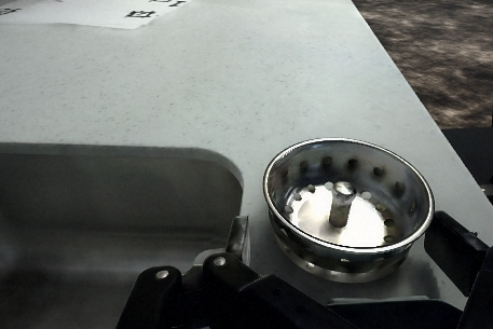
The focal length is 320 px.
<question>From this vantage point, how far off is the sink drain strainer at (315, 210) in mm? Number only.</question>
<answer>181</answer>
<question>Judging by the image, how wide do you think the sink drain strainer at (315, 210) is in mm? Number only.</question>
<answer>75</answer>
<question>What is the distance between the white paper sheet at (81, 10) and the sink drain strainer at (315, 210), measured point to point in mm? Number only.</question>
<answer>558</answer>
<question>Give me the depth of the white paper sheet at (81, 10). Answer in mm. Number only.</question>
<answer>526</answer>
